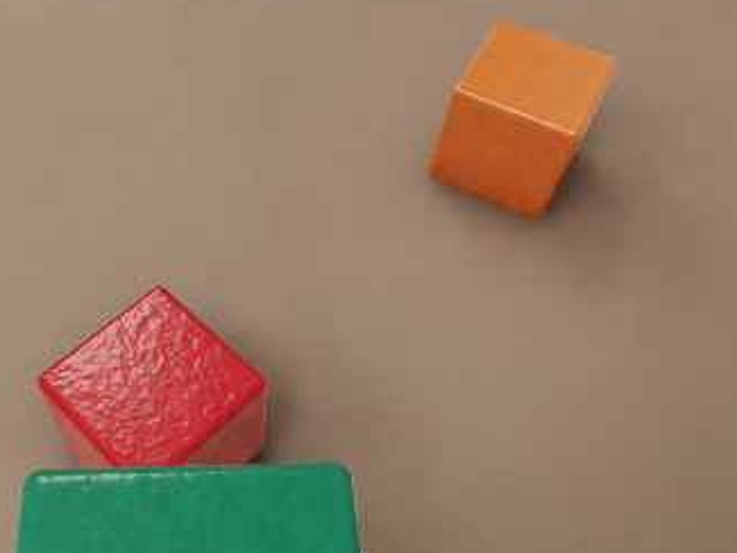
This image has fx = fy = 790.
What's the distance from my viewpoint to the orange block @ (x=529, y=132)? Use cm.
30.4 cm

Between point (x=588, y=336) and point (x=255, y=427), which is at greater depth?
Point (x=588, y=336)

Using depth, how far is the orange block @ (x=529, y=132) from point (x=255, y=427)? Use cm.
15.0 cm

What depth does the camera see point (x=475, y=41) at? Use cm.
39.8 cm

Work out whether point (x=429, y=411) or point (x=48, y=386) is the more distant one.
Point (x=429, y=411)

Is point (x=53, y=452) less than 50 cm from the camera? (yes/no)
Yes

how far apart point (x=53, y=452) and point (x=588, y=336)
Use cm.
19.7 cm

